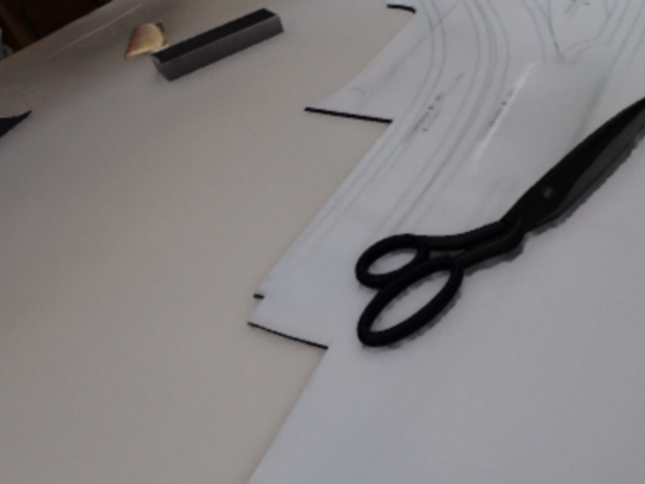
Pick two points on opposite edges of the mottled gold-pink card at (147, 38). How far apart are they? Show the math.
True size ≈ 5.3 cm
Opposite edges: (127, 44), (166, 34)
Size in the image = √((166 - 127)² + (44 - 34)²) = 40 px
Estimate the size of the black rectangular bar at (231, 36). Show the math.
True size ≈ 16.1 cm
Opposite edges: (156, 69), (280, 16)
Size in the image = √((280 - 156)² + (69 - 16)²) = 135 px
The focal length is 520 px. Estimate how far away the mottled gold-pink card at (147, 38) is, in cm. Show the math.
Depth = focal length × true size / size in the image = 520 × 5.3 / 40 = 68.9 cm
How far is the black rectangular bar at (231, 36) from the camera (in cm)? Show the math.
Depth = focal length × true size / size in the image = 520 × 16.1 / 135 = 62.0 cm
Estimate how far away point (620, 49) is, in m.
0.498
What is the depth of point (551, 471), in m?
0.241
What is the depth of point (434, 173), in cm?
40.7
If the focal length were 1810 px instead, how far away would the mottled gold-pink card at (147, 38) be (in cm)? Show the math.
Depth = focal length × true size / size in the image = 1810 × 5.3 / 40 = 239.8 cm
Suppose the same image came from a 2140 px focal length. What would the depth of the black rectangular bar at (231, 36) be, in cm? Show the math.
Depth = focal length × true size / size in the image = 2140 × 16.1 / 135 = 255.2 cm
